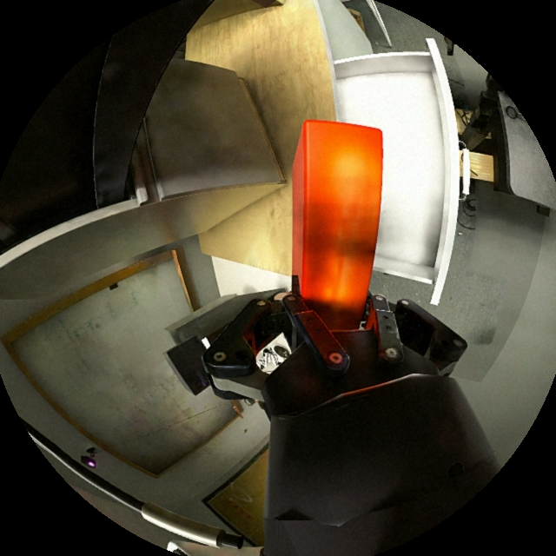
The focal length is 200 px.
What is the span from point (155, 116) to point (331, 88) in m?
0.35

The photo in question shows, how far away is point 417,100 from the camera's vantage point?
266 millimetres

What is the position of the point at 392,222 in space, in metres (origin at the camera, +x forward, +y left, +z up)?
(0.458, -0.298, 0.144)

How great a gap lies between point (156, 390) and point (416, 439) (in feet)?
4.97

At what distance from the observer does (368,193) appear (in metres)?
0.10

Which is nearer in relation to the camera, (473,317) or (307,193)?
(307,193)

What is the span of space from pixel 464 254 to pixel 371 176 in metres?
1.27

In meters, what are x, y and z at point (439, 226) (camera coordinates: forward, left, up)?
(0.376, -0.396, 0.127)

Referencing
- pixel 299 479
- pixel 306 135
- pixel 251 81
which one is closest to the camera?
pixel 299 479

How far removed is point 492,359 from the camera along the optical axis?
787 mm

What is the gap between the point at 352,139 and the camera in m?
0.09

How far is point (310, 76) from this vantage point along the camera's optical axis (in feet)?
0.95

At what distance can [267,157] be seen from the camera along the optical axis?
0.39 metres

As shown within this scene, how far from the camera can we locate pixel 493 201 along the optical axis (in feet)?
1.93

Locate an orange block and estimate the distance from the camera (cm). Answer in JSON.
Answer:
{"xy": [319, 250], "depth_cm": 11.5}

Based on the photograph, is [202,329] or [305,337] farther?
[202,329]

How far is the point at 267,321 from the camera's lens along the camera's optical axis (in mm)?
121

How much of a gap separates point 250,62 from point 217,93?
22.0cm
